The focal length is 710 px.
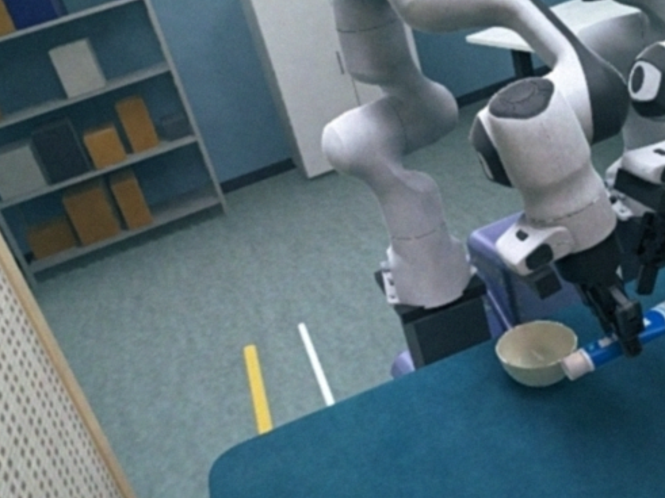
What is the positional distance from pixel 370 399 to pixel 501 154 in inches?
21.72

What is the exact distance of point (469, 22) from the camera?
0.877 metres

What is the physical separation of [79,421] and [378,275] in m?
0.683

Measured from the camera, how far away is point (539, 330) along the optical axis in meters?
1.113

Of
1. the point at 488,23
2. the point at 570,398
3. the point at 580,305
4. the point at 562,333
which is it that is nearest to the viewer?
the point at 488,23

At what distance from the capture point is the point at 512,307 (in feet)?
4.646

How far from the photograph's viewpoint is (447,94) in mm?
1234

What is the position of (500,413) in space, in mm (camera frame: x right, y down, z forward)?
(244, 239, 1037)

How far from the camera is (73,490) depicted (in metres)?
0.894

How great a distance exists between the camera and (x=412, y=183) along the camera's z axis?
1243 millimetres

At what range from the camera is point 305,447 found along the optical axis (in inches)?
43.26

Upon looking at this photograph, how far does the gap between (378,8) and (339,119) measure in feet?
0.653

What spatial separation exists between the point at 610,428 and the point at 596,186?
38.4 centimetres

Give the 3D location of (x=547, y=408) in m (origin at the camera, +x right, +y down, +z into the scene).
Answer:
(0.308, 0.227, 1.018)

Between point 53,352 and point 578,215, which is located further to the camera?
point 53,352

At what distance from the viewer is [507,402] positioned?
3.456 feet

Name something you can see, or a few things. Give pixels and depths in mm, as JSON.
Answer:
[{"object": "bowl", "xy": [522, 356], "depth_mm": 1115}]

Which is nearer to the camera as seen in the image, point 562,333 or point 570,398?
point 570,398
